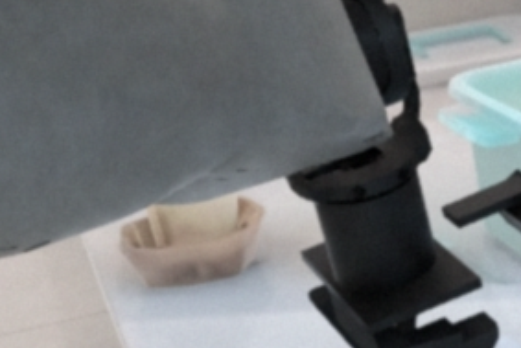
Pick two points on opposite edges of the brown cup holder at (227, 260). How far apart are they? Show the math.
Real size ≈ 10.4 cm
Edge pixels: (128, 261), (259, 230)
Size in pixels = √((259 - 128)² + (261 - 230)²) = 135 px
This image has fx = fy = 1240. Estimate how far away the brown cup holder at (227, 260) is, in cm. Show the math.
Distance = focal length · real size / size in pixels = 1240 · 10.4 / 135 = 95.5 cm
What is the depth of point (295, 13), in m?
0.491
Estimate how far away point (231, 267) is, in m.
0.941
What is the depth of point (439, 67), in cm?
134.6
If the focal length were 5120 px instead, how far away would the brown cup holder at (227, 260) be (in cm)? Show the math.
Distance = focal length · real size / size in pixels = 5120 · 10.4 / 135 = 394.4 cm
